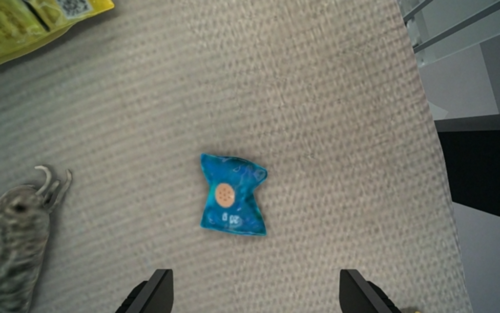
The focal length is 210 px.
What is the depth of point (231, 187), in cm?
20.9
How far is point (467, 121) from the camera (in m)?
0.429
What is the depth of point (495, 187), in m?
0.326
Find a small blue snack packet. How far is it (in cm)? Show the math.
Location: (227, 208)
Edges: (233, 233), (234, 156)
Span in pixels = sqrt((234 - 233)^2 + (233 - 156)^2) = 77 px
Real span: about 8.1 cm
Distance from the camera = focal length * real span / span in pixels = 210 * 8.1 / 77 = 22.1 cm
